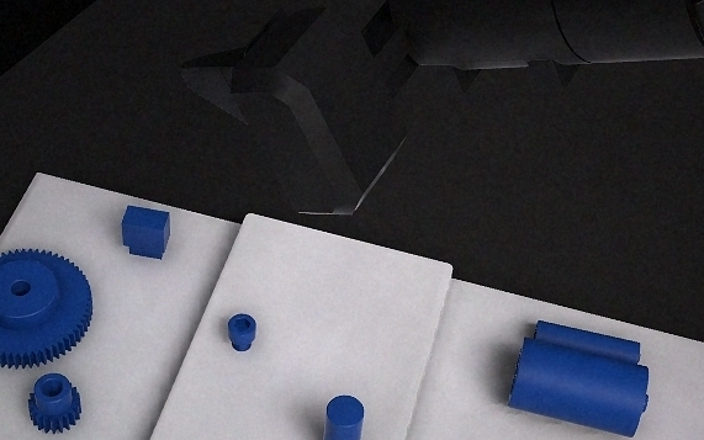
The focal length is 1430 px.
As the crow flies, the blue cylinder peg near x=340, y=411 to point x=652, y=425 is 0.158 metres.
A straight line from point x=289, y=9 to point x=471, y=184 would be 0.165 metres long.
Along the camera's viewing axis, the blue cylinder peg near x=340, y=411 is 0.596 metres out.
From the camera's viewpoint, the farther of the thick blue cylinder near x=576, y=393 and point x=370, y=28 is the thick blue cylinder near x=576, y=393.
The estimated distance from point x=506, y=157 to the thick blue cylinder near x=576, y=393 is 0.177 metres.
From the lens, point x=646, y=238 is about 0.742 metres away.
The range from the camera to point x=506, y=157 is 0.772 metres.
